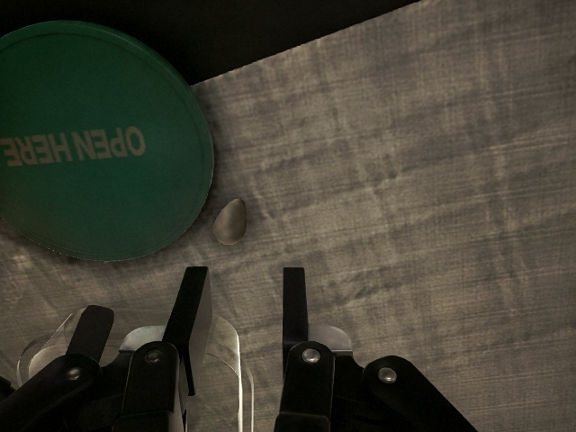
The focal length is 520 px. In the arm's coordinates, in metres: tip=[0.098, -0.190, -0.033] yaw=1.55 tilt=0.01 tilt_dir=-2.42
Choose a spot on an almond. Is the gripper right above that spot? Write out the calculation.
Almond: at (230, 215)
Going straight down, the gripper lands at: (252, 240)
Offset right in the picture ≈ -0.007 m
Offset up in the picture ≈ 0.016 m
Picture right, in the arm's axes = (cos(yaw), sin(yaw)) = (cos(1.55), sin(1.55)) = (0.021, 1.000)
Picture up, in the arm's axes = (-sin(yaw), cos(yaw)) = (-1.000, 0.021)
Move = offset right × picture right + offset up × picture up = -0.007 × (0.021, 1.000) + 0.016 × (-1.000, 0.021) = (-0.016, -0.007) m
Goal = tip + move = (0.098, -0.190) + (-0.016, -0.007) = (0.082, -0.197) m
Distance to move = √((-0.016)² + (-0.007)²) = 0.017 m
Lined up (within 0.02 m)? 0.017 < 0.02, so yes
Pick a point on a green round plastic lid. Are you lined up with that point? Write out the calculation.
Green round plastic lid: at (104, 192)
Going straight down, the gripper lands at: (252, 240)
Offset right in the picture ≈ -0.053 m
Offset up in the picture ≈ 0.025 m
Picture right, in the arm's axes = (cos(yaw), sin(yaw)) = (cos(1.55), sin(1.55)) = (0.021, 1.000)
Picture up, in the arm's axes = (-sin(yaw), cos(yaw)) = (-1.000, 0.021)
Move = offset right × picture right + offset up × picture up = -0.053 × (0.021, 1.000) + 0.025 × (-1.000, 0.021) = (-0.026, -0.052) m
Goal = tip + move = (0.098, -0.190) + (-0.026, -0.052) = (0.072, -0.242) m
Distance to move = √((-0.026)² + (-0.052)²) = 0.058 m
Lined up (within 0.02 m)? 0.058 ≥ 0.02, so no
